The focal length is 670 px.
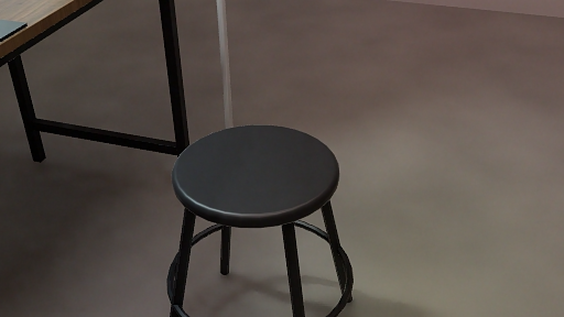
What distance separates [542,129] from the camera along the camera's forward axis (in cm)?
225.4

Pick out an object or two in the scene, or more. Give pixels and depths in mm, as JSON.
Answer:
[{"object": "stool", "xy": [240, 192], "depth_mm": 1197}]

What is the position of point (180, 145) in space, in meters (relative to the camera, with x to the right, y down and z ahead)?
(-0.290, -0.036, 1.901)

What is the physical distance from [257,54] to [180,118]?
100.9 centimetres

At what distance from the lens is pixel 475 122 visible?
2.30 meters

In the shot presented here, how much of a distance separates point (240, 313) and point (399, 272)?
0.41 metres

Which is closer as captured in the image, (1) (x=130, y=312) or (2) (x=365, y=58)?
(1) (x=130, y=312)

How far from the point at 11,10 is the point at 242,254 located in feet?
2.78

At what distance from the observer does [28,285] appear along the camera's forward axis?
1.66 meters

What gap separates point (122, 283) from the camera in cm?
166.5

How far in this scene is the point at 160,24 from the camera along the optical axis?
307.4 centimetres

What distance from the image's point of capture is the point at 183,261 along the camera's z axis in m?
1.29

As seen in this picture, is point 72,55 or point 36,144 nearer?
point 36,144

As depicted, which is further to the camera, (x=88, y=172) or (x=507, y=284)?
(x=88, y=172)

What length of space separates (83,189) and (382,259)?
2.995 ft

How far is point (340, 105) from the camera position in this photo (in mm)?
2414

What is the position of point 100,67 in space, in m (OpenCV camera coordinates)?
(-0.732, -0.367, 2.702)

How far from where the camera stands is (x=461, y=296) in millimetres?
1611
